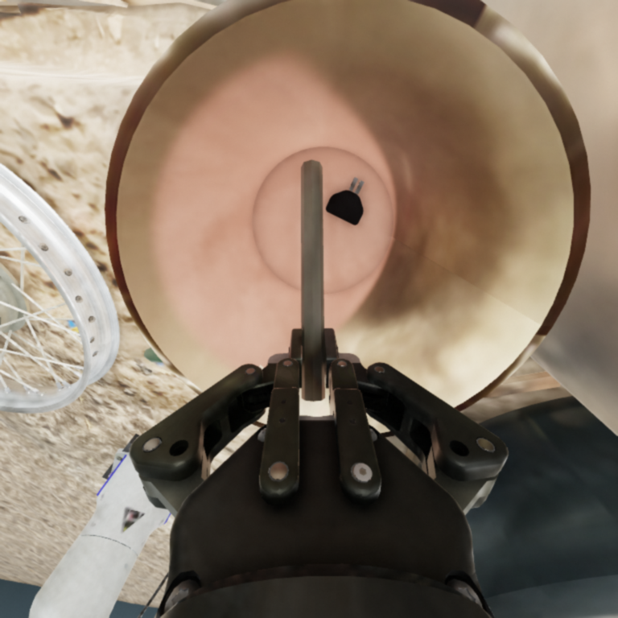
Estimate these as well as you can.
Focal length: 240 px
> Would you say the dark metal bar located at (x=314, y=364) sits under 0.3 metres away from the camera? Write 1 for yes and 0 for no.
1
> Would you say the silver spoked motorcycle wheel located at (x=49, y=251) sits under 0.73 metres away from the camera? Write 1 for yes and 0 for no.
1
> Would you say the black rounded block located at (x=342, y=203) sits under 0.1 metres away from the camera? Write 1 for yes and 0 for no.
0
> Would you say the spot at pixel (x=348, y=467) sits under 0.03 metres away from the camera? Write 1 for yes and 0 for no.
0
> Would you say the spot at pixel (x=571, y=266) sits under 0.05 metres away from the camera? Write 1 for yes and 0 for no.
0
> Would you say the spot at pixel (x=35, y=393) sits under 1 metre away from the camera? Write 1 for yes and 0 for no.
1
